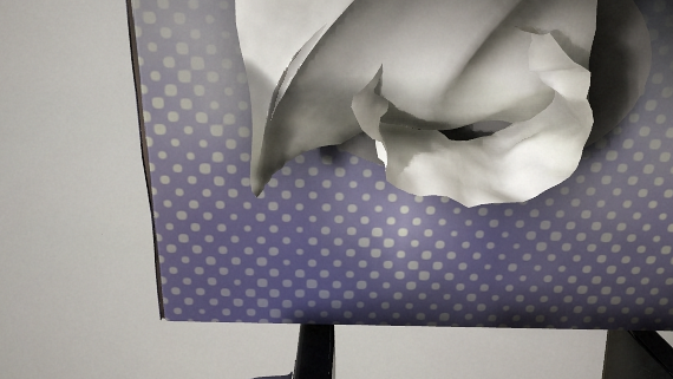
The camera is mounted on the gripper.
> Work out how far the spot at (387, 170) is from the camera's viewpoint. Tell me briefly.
103 mm or so.
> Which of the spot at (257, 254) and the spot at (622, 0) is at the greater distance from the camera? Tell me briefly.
The spot at (257, 254) is further.
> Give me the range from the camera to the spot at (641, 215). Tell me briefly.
I'd estimate 130 mm.
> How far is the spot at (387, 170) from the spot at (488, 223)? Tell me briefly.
About 37 mm.
